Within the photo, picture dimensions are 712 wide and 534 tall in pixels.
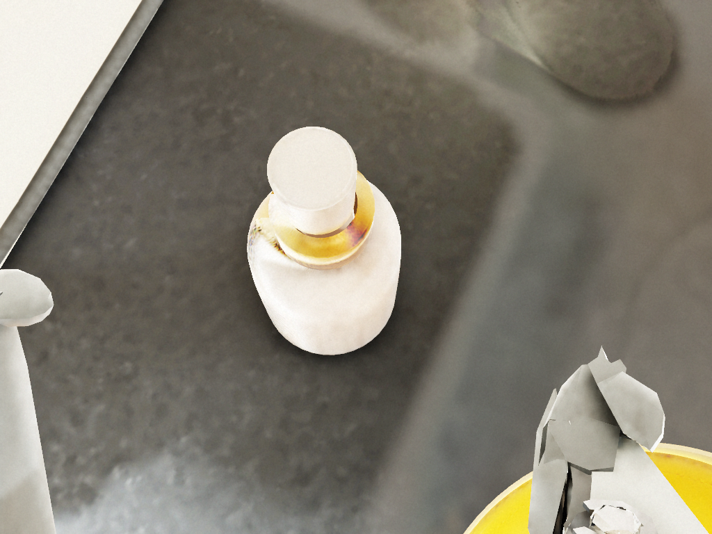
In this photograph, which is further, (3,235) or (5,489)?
(3,235)

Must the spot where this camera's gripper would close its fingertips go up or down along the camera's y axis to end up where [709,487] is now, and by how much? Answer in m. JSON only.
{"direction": "down", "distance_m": 0.033}

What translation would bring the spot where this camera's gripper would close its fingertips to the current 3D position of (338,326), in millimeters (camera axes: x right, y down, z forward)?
(5, -8, 44)

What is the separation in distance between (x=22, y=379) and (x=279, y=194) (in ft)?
0.163

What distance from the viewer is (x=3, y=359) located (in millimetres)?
106

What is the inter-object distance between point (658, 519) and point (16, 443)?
0.273 feet

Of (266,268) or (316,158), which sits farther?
(266,268)

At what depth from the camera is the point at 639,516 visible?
85 mm

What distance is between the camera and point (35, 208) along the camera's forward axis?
0.230m

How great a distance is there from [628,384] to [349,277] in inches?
2.64

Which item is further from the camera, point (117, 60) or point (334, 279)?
point (117, 60)

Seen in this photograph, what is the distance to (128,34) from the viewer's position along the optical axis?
0.795ft

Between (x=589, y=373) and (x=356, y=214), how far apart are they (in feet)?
0.171

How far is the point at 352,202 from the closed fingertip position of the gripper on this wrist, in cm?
3.5

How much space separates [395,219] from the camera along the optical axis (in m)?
0.178

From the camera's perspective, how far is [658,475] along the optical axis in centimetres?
10.6

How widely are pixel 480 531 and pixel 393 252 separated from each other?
0.250 ft

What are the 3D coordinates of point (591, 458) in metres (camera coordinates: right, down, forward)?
(0.031, 0.025, 0.107)

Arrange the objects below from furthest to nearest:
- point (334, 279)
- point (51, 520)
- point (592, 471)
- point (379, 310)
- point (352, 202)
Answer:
1. point (379, 310)
2. point (334, 279)
3. point (352, 202)
4. point (51, 520)
5. point (592, 471)

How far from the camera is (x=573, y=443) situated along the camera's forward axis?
11.1 centimetres

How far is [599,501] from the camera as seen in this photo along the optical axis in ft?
0.286

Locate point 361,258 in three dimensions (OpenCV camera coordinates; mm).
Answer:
(1, -2, 168)

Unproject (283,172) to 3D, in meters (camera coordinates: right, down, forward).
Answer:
(-0.012, -0.016, 0.138)

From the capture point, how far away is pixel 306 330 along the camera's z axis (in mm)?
189

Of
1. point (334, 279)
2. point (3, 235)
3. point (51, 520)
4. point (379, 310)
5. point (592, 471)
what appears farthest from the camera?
point (3, 235)

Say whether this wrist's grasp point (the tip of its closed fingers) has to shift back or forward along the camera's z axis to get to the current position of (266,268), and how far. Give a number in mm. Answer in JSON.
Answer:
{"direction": "forward", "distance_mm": 31}
